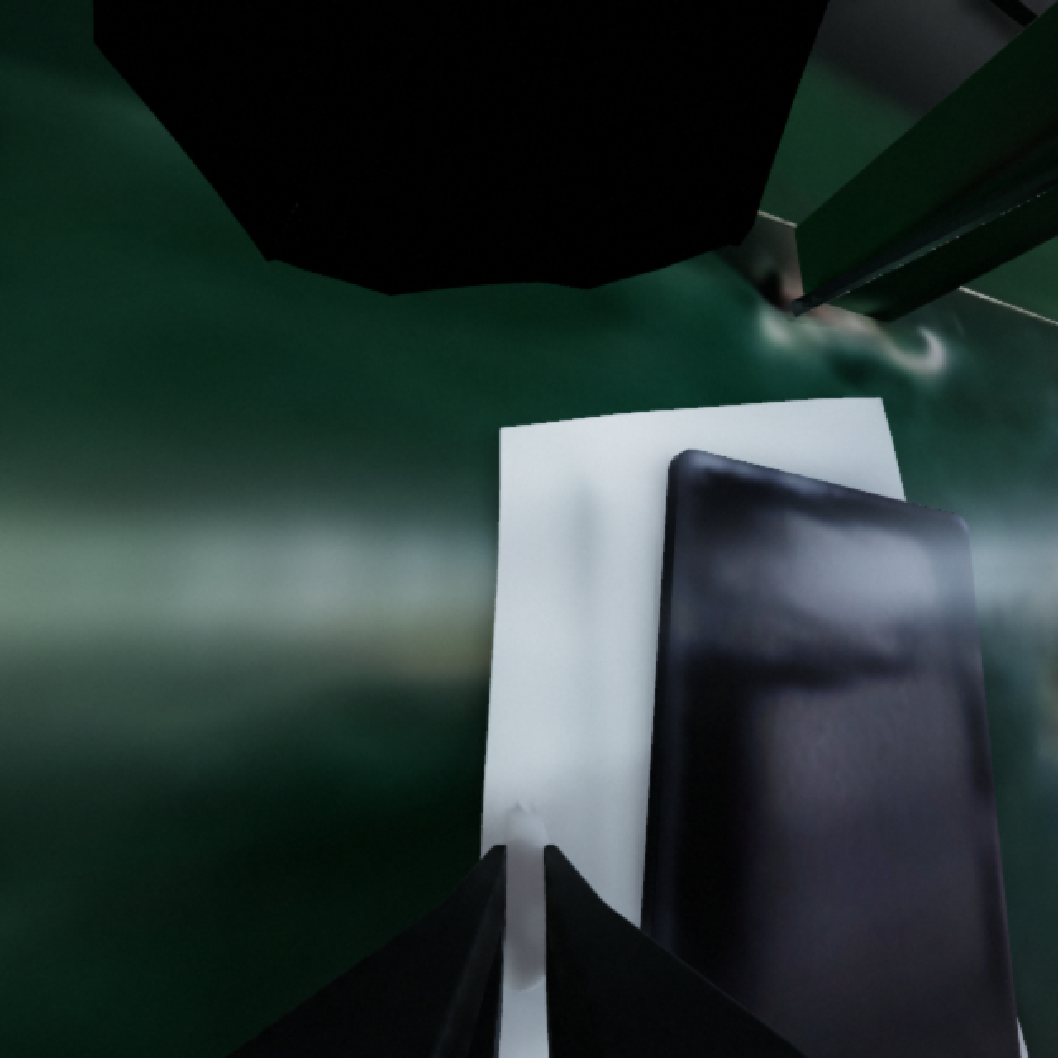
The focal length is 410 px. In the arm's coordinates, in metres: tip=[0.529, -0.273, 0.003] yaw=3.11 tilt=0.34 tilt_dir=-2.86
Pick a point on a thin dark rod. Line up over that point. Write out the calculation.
Thin dark rod: at (1032, 190)
Spot straight below the gripper: (507, 840)
Error right in the image ≈ 0.138 m
Error up in the image ≈ 0.178 m
Image right, in the arm's axes = (cos(yaw), sin(yaw)) = (cos(3.11), sin(3.11)) = (-1.000, 0.032)
Image up, in the arm's axes = (-sin(yaw), cos(yaw)) = (-0.032, -1.000)
Move = error right × image right + error up × image up = 0.138 × (-1.000, 0.032) + 0.178 × (-0.032, -1.000) = (-0.144, -0.174) m
Target = tip + move = (0.529, -0.273) + (-0.144, -0.174) = (0.385, -0.447) m
Length of the move = √((-0.144)² + (-0.174)²) = 0.226 m
Lined up before moving (within 0.02 m)? 0.226 ≥ 0.02, so no
